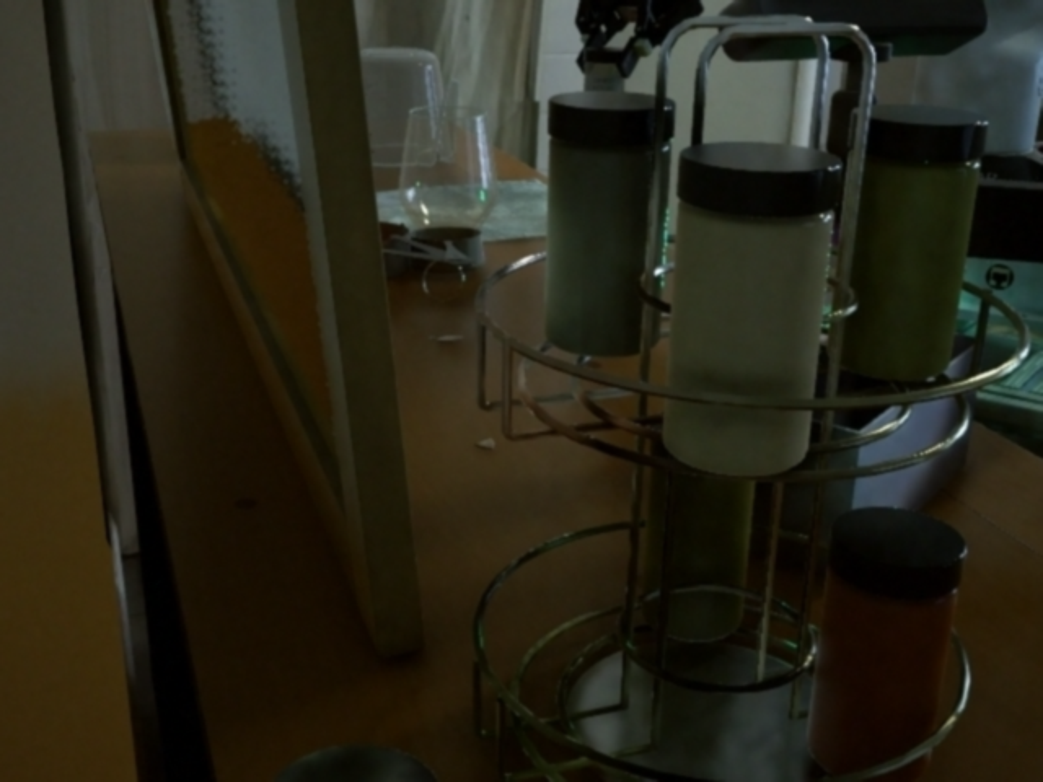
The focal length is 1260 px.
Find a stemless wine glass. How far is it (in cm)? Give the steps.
Location: (450, 194)
Endpoints: (400, 167), (495, 167)
Size in pixels = 495 - 400 = 95 px
True size ~ 8.3 cm
Distance from the camera = focal length * true size / size in pixels = 1260 * 8.3 / 95 = 110.1 cm
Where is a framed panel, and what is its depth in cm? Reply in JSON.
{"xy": [289, 168], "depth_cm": 55.7}
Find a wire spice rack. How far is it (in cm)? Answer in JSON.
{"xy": [740, 706], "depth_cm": 48.4}
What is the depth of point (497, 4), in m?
2.247
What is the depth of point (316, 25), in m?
0.420
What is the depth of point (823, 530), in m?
0.581
